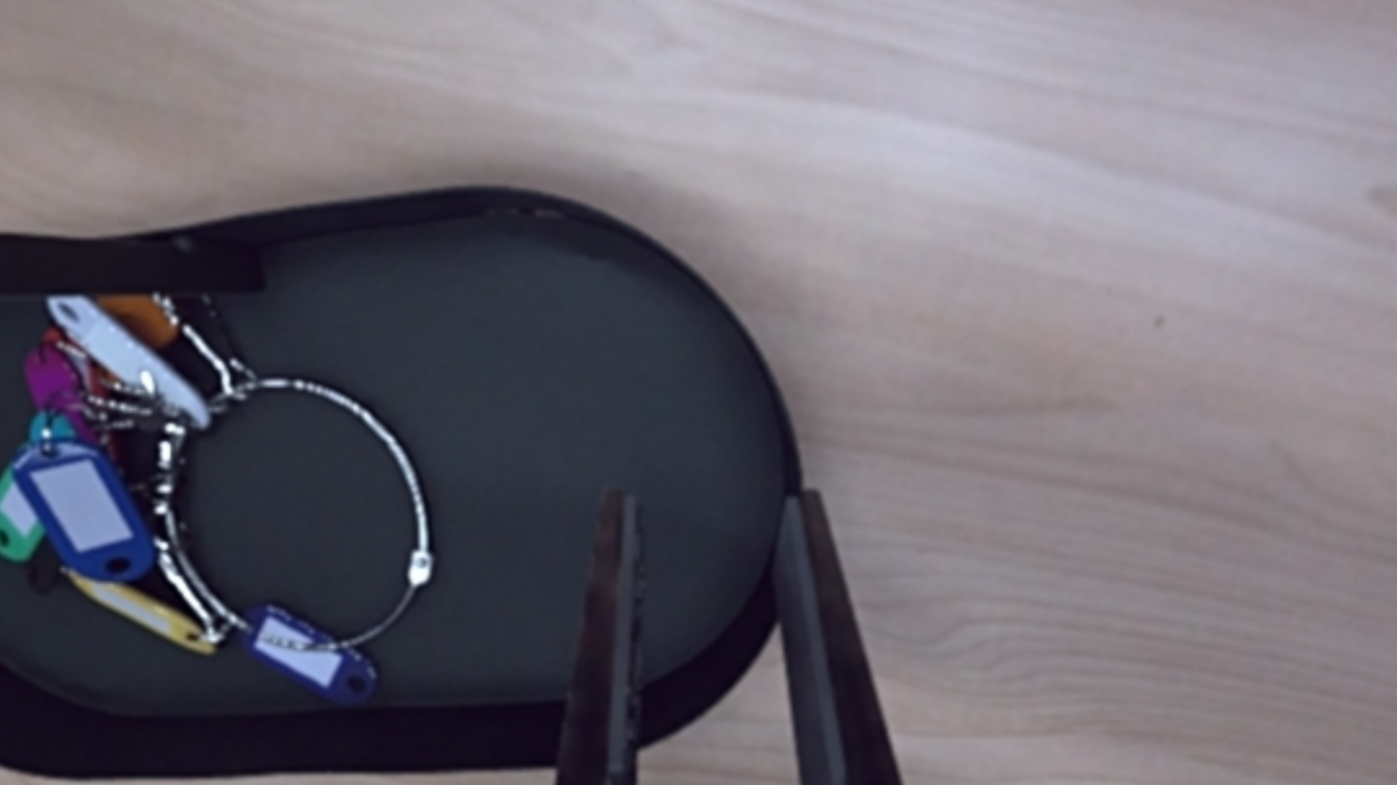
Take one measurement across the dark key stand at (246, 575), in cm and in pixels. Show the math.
Physical size ~ 16.3 cm
Edges: (236, 214), (252, 776)
Size in the image = sqrt((252 - 236)**2 + (776 - 214)**2) = 562 px
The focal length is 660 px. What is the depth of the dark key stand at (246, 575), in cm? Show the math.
Distance = focal length * physical size / size in the image = 660 * 16.3 / 562 = 19.1 cm
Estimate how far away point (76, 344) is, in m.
0.19
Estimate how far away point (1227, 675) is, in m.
0.19
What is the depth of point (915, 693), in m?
0.20
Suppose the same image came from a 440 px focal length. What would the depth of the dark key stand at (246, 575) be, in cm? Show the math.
Distance = focal length * physical size / size in the image = 440 * 16.3 / 562 = 12.8 cm
